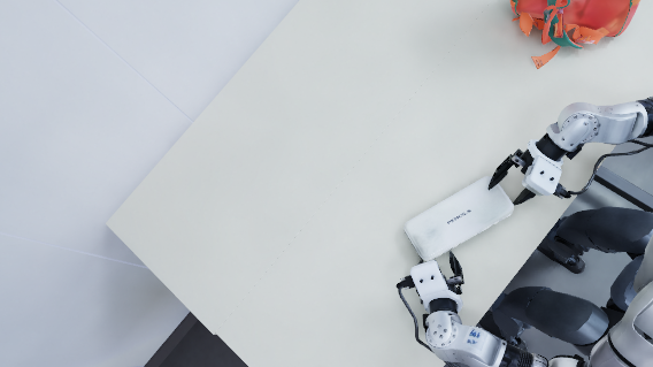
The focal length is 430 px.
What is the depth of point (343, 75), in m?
0.989
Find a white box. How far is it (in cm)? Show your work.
Pixel: (428, 238)
Endpoints: (412, 244), (504, 191)
Size in the image = sqrt((504 - 412)**2 + (244 - 191)**2) = 106 px
Real size ~ 20.2 cm
Distance from the camera = focal length * real size / size in the image = 430 * 20.2 / 106 = 81.9 cm
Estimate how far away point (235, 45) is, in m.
1.006
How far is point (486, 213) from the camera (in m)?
0.814
